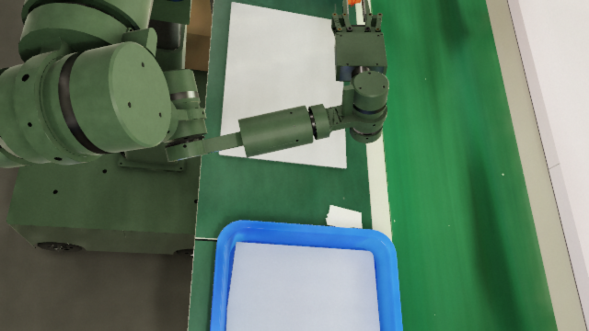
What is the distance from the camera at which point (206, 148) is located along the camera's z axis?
2.337 ft

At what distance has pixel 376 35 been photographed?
89.6 centimetres

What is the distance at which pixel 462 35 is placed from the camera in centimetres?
125.2

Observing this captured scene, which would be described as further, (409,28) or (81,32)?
(409,28)

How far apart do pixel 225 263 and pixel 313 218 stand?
0.205 m

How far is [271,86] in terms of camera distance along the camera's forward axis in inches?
40.68

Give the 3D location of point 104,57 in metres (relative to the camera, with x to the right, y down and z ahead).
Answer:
(-0.145, -0.083, 0.356)

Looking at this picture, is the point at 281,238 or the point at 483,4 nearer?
the point at 281,238

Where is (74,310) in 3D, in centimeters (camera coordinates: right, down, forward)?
(-67.7, 44.5, 143.3)

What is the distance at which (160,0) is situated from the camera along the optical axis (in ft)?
2.102

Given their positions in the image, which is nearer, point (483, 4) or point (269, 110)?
point (269, 110)

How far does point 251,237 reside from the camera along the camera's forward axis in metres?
0.876

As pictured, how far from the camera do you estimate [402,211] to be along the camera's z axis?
0.999 meters

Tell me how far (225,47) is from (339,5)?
1.089 feet

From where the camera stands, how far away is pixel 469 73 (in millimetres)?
1204

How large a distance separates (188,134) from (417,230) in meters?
0.543

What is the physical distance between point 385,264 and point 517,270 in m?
0.329
